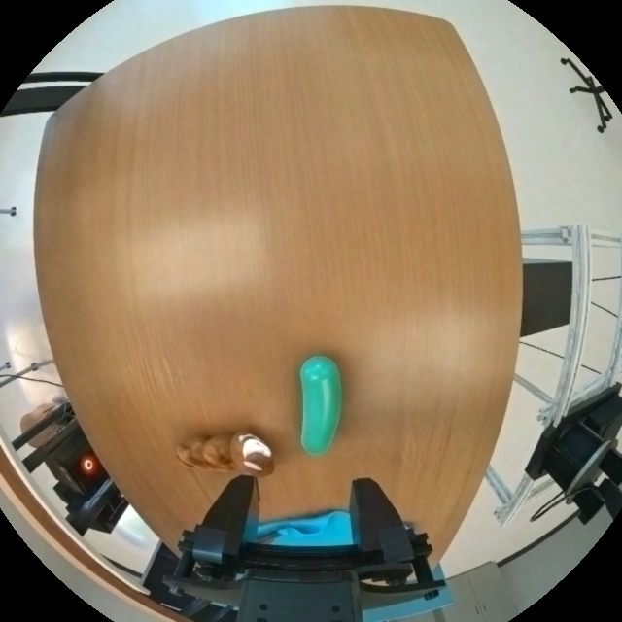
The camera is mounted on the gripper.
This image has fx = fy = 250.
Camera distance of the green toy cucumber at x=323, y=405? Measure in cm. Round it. About 14 cm
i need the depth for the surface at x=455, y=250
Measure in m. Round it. About 0.15 m
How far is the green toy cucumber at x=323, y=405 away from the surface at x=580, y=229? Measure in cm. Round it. About 31 cm
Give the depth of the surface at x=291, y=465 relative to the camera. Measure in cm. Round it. About 18 cm
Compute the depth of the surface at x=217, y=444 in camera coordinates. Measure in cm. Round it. About 16 cm
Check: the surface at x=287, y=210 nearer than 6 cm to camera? Nope
